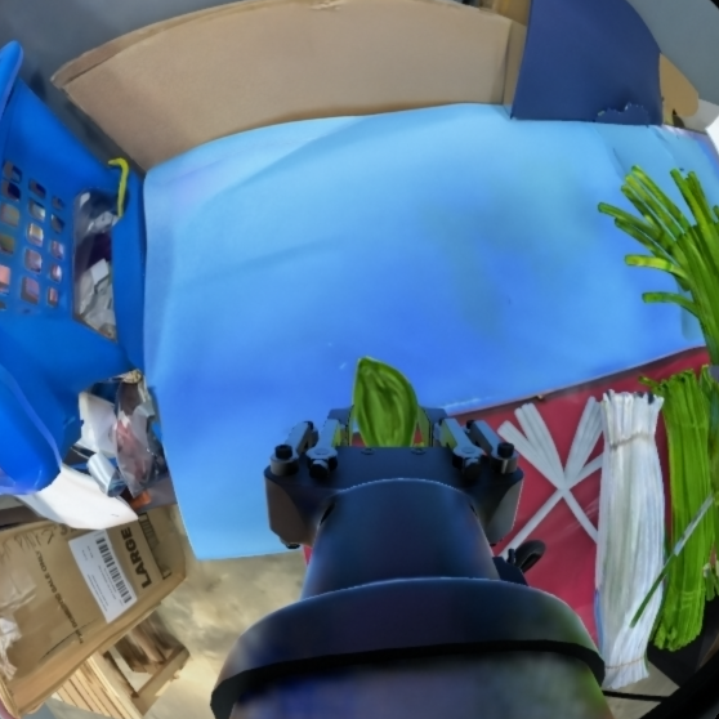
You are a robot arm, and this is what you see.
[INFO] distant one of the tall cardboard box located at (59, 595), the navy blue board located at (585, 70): The tall cardboard box
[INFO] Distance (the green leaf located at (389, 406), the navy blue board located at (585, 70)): 43.6 centimetres
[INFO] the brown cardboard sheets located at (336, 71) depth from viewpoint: 26.5 centimetres
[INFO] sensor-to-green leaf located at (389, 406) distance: 23.0 centimetres
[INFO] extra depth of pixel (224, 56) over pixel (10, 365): 5.2 centimetres
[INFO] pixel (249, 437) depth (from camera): 28.3 centimetres
